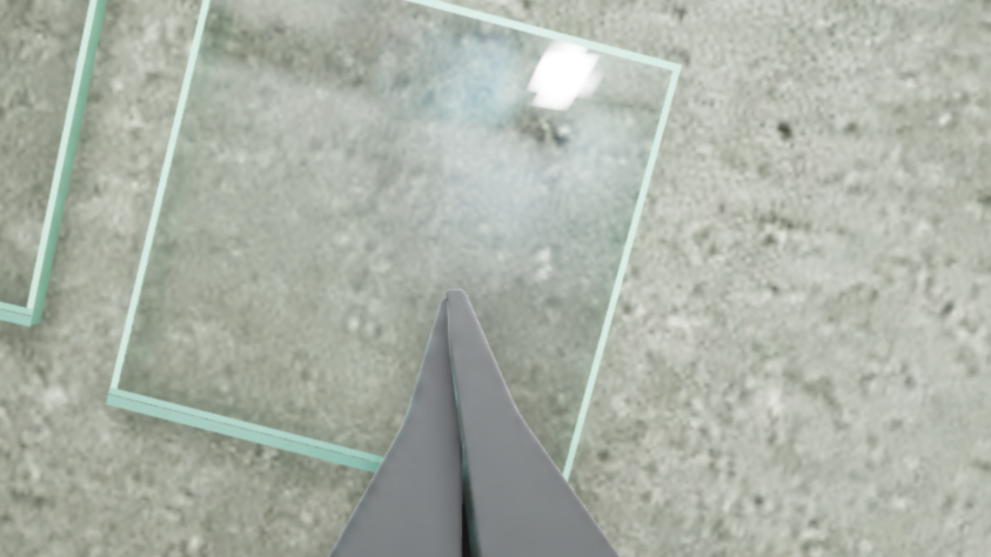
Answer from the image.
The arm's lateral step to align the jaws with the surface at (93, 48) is 3.0 inches to the left.
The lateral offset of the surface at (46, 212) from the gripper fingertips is 3.4 inches to the left.
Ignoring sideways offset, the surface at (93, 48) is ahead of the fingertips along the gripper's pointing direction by 1.7 inches.
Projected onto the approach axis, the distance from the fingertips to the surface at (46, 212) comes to 0.7 inches.
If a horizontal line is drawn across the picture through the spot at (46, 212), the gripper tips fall below it.
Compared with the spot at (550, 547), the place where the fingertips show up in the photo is higher.
